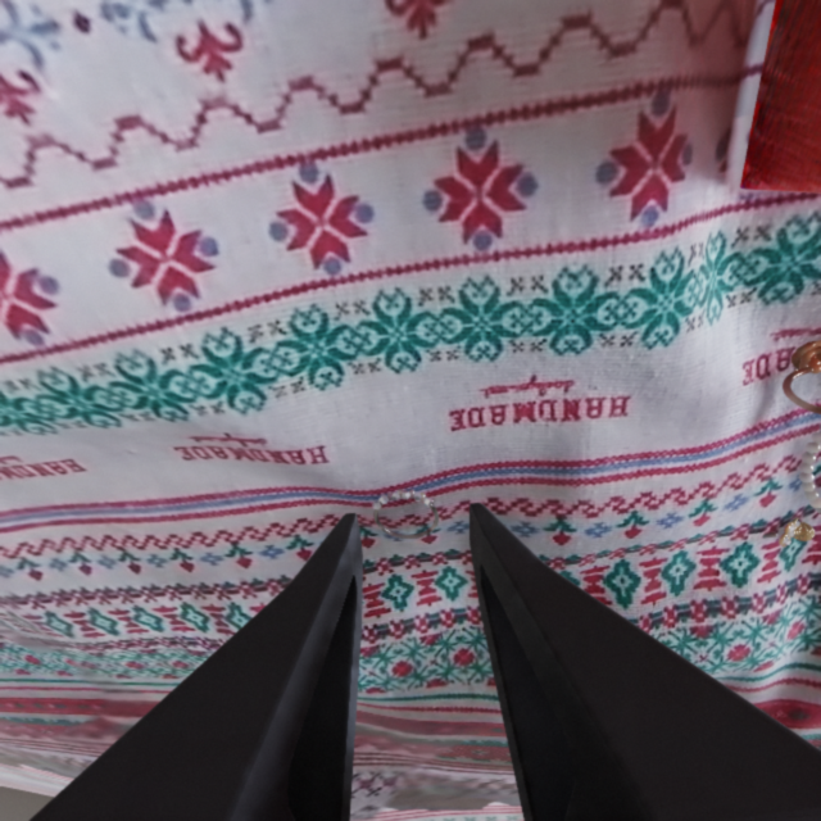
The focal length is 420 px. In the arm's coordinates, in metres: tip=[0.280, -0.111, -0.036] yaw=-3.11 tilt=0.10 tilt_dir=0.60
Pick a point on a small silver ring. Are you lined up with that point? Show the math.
Small silver ring: at (429, 500)
Where the gripper would land: (415, 498)
Gap right in the picture: about 0.004 m
Gap up in the picture: about 0.003 m
Picture right, in the arm's axes = (cos(yaw), sin(yaw)) = (cos(-3.11), sin(-3.11)) = (-1.000, -0.032)
Picture up, in the arm's axes = (-sin(yaw), cos(yaw)) = (0.032, -1.000)
Move = gap right * picture right + gap up * picture up = 0.004 * (-1.000, -0.032) + 0.003 * (0.032, -1.000) = (-0.004, -0.003) m
Target = tip + move = (0.280, -0.111) + (-0.004, -0.003) = (0.276, -0.114) m
Length of the move = sqrt((-0.004)^2 + (-0.003)^2) = 0.005 m
Lined up (within 0.02 m)? 0.005 < 0.02, so yes
